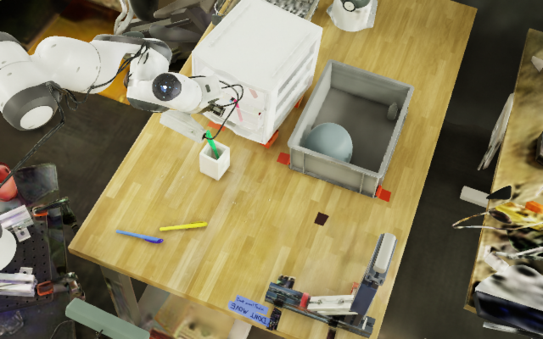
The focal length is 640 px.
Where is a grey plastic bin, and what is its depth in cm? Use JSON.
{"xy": [371, 99], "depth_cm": 218.7}
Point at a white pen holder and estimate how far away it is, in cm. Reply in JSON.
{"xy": [208, 153], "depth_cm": 197.4}
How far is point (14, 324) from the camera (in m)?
1.681
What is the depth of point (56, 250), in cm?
180.3
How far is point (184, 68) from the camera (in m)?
2.225
